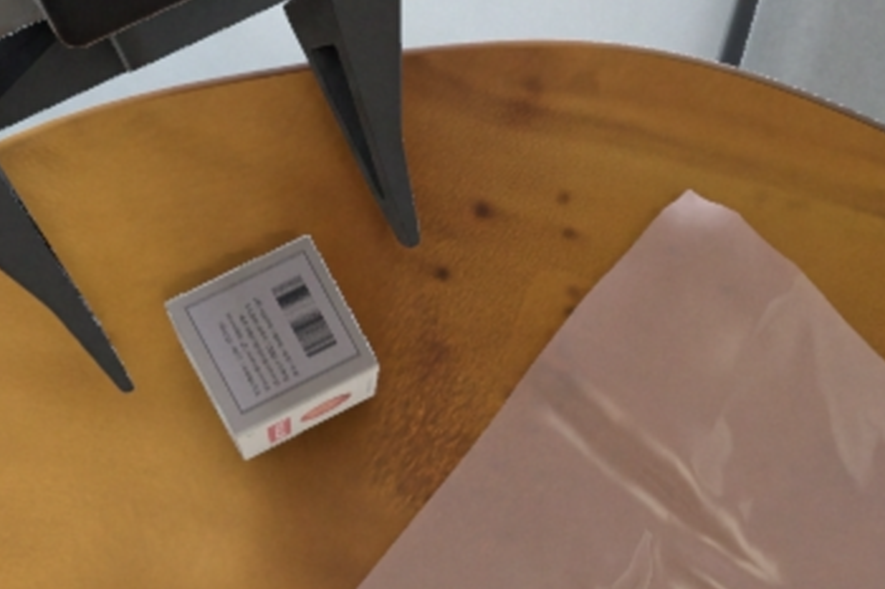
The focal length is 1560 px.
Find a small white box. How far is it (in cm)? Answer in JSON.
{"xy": [297, 372], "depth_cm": 43.1}
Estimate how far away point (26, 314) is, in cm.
46.6
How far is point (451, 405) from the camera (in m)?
0.480
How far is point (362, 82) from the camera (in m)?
0.407
